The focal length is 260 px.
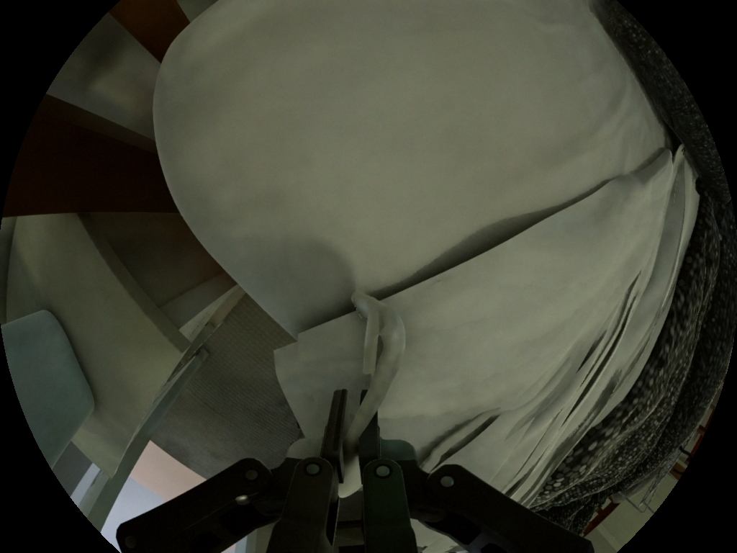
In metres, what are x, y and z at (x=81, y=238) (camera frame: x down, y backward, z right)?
(-0.032, -0.115, -0.241)

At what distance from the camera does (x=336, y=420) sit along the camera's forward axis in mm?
84

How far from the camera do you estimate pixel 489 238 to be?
5.04 inches

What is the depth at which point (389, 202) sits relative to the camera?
11.2cm

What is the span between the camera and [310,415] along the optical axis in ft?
0.45

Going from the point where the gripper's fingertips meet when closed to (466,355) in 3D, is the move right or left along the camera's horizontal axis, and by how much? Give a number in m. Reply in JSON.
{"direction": "right", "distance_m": 0.056}

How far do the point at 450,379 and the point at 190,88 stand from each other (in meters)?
0.19

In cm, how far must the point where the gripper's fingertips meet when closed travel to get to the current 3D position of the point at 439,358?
4.7

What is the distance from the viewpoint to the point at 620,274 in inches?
5.22

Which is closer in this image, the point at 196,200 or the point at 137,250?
the point at 196,200

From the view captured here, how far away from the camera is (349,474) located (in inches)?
3.56

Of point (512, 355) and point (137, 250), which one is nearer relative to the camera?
point (512, 355)

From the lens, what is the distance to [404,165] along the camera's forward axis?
107 mm

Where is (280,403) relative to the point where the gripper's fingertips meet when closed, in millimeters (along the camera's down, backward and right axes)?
(460, -808, -354)

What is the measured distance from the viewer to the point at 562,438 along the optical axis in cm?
18.2

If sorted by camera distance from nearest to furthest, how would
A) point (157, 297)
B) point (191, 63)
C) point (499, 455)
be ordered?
point (191, 63)
point (499, 455)
point (157, 297)

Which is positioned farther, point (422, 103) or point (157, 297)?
point (157, 297)

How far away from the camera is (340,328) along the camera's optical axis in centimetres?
12.4

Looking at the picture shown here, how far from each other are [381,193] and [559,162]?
0.13 metres

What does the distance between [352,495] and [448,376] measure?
5.243 ft

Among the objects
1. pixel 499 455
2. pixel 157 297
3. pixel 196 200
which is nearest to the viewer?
pixel 196 200

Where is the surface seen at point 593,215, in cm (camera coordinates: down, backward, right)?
(-4.2, -12.6, 15.7)

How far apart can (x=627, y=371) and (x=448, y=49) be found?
0.42 meters

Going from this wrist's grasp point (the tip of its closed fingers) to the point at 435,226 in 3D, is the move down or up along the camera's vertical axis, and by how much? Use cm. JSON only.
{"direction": "up", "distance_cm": 8.3}

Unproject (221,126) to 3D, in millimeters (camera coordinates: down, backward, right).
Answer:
(-64, -83, -63)

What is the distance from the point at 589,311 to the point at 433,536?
0.684 feet

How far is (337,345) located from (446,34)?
0.18 meters
